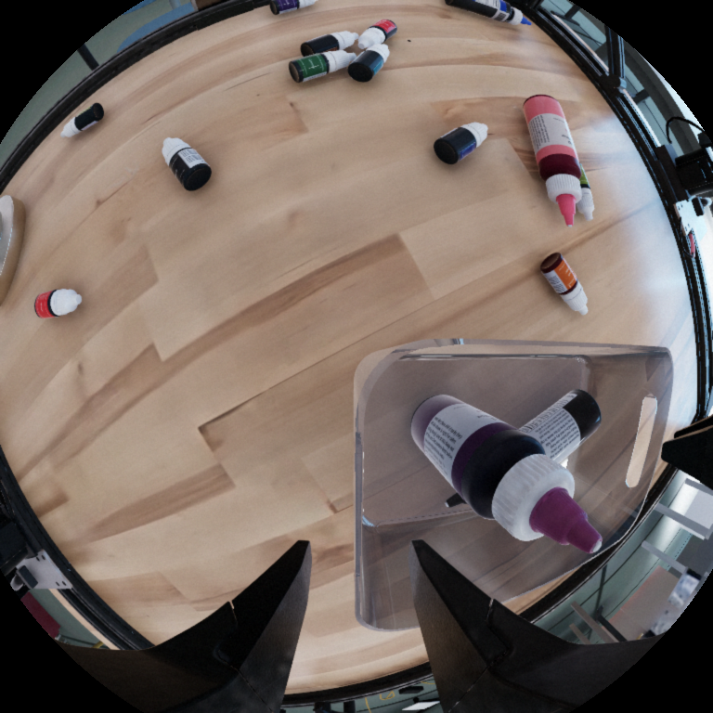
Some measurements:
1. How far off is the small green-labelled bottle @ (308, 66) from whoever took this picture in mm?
118 mm.
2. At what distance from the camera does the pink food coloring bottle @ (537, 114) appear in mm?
132 mm.
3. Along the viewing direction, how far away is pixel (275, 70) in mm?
131 mm.
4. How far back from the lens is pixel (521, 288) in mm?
163 mm.
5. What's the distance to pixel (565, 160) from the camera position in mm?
127 mm.
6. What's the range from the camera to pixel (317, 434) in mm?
155 mm.
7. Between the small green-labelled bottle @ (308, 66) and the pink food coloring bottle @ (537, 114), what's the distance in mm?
171 mm.
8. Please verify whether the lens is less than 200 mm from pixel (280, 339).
Yes.
